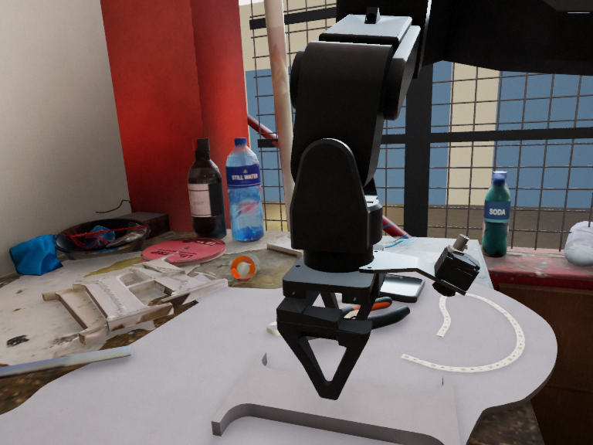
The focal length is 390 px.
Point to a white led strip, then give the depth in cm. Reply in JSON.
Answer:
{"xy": [514, 356], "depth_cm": 42.6}

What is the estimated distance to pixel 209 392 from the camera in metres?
0.393

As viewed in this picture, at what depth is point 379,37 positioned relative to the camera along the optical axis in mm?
290

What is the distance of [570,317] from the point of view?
802mm

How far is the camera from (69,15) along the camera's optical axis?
0.903 meters

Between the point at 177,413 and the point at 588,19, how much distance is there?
55.0cm

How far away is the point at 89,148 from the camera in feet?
3.180

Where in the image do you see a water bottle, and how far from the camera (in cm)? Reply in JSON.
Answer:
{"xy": [251, 218], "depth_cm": 91.2}

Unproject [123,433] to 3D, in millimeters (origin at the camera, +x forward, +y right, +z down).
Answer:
(345, -152, 186)

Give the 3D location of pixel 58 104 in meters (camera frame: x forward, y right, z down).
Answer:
(0.885, -0.539, -0.267)

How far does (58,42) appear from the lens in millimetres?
879

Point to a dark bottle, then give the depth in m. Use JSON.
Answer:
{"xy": [208, 214], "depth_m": 0.935}

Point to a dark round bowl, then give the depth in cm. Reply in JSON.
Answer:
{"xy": [113, 243], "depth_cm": 87.4}

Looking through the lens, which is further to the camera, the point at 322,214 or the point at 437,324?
the point at 437,324

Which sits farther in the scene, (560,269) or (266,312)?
(560,269)

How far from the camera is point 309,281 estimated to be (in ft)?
0.924

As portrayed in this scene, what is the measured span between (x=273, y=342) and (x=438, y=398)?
0.202 m

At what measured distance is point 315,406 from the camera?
1.135 ft

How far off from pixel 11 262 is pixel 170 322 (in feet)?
1.600

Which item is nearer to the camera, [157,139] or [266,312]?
[266,312]

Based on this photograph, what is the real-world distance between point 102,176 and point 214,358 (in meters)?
0.742
